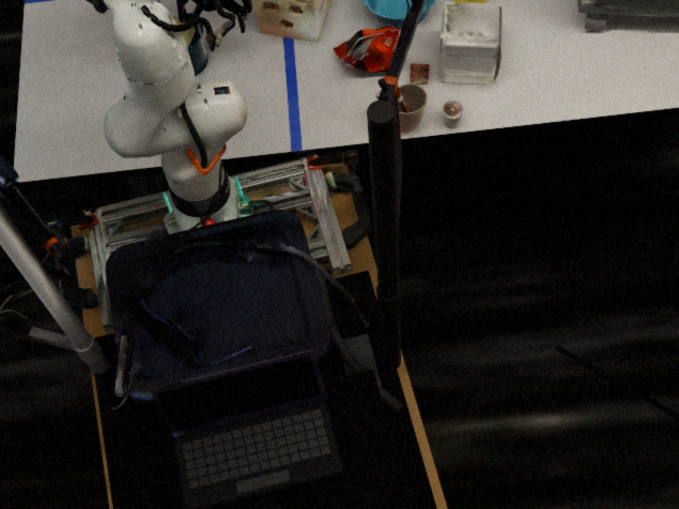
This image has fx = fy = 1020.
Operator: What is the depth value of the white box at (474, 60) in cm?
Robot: That's 216 cm.
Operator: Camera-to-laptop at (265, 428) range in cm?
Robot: That's 174 cm.
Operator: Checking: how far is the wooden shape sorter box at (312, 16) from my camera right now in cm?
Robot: Approximately 223 cm.
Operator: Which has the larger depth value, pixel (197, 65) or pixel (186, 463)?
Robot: Pixel (197, 65).
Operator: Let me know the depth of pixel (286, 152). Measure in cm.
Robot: Estimated at 219 cm.
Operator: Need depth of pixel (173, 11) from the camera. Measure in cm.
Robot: Somewhere near 238 cm.
